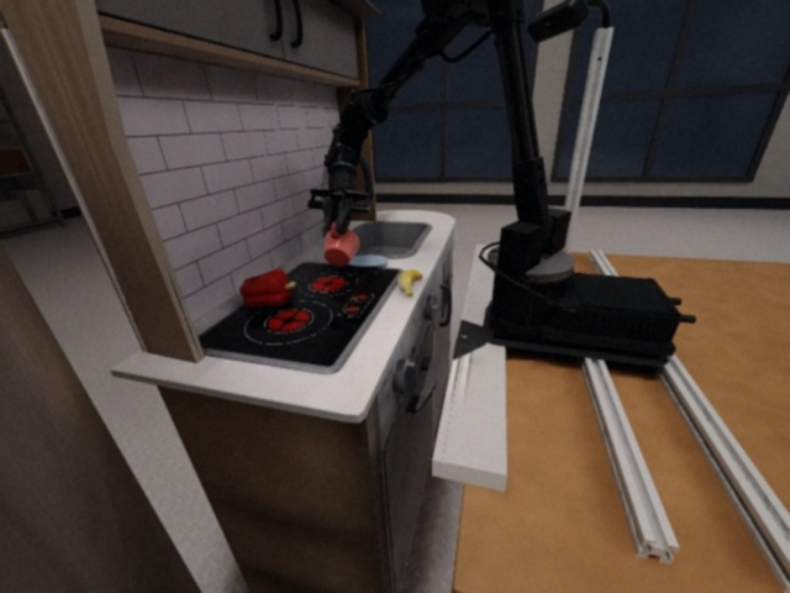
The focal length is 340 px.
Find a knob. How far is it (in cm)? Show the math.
Position in the image: (403, 367)
Endpoints: (404, 358), (404, 395)
Apparent span = 395 - 358 = 37 px
Real span: about 4.1 cm
Distance from the camera = focal length * real span / apparent span = 340 * 4.1 / 37 = 37.7 cm
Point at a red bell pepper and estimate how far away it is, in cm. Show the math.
Position in the image: (251, 290)
Endpoints: (243, 298), (294, 282)
Apparent span = sqrt((294 - 243)^2 + (298 - 282)^2) = 53 px
Real span: about 7.1 cm
Distance from the camera = focal length * real span / apparent span = 340 * 7.1 / 53 = 45.5 cm
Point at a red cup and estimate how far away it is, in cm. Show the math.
Position in the image: (335, 245)
Endpoints: (330, 264), (348, 229)
Apparent span = sqrt((348 - 330)^2 + (264 - 229)^2) = 39 px
Real span: about 6.2 cm
Distance from the camera = focal length * real span / apparent span = 340 * 6.2 / 39 = 54.1 cm
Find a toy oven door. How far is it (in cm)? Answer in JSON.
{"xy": [410, 442], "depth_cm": 52.2}
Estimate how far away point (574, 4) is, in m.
0.392
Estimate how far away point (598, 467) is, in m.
0.297
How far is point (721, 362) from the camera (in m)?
0.413
